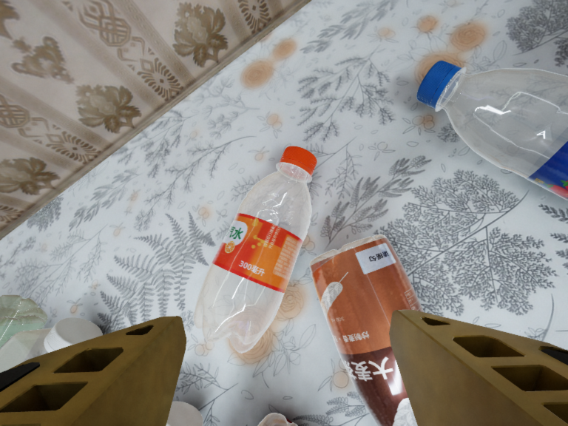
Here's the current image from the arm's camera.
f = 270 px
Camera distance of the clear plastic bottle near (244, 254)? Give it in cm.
About 18.6 cm.
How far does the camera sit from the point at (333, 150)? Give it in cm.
About 25.2 cm.
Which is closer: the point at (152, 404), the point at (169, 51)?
The point at (152, 404).
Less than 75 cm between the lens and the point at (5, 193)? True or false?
True.
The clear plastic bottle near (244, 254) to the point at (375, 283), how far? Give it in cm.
About 8.5 cm.
